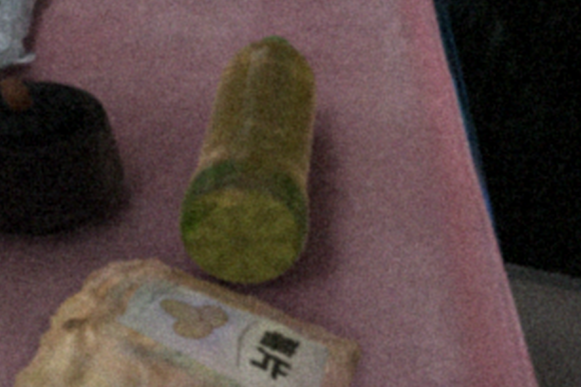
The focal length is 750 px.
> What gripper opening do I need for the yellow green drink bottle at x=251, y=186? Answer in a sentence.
It's about 6.0 cm across.
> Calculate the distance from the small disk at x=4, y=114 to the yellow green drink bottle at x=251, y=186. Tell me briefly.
Just about 14.4 cm.
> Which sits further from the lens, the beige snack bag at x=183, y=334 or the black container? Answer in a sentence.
My answer is the black container.
